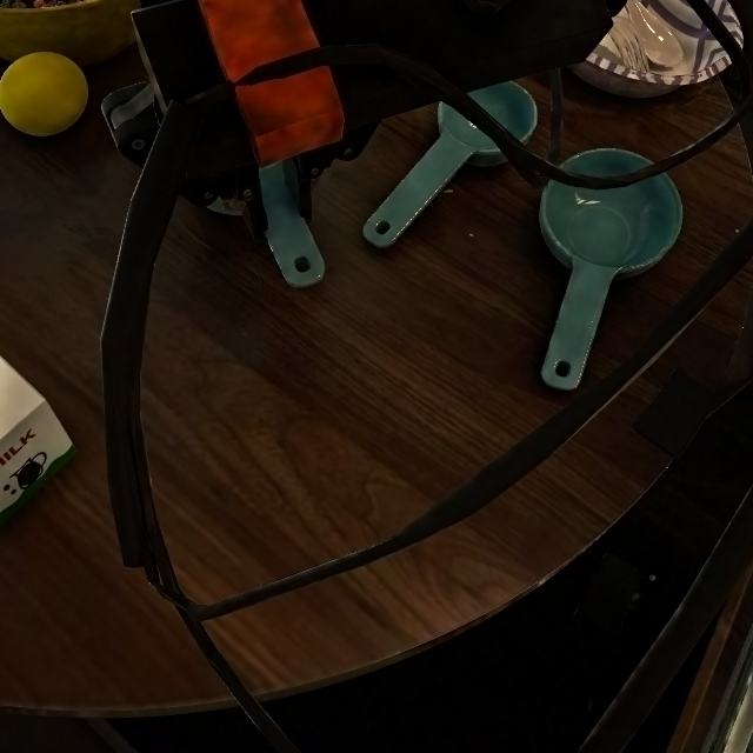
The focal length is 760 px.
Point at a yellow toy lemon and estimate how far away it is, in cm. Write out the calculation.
Pixel: (37, 101)
Opposite edges: (44, 51), (44, 136)
Apparent size = 136 - 51 = 85 px
Real size ≈ 4.9 cm
Depth = focal length × real size / apparent size = 760 × 4.9 / 85 = 43.8 cm
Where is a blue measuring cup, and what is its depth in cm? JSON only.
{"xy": [425, 175], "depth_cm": 46.7}
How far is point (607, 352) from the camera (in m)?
0.44
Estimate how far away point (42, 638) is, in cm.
33.7
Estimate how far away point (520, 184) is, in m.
0.50
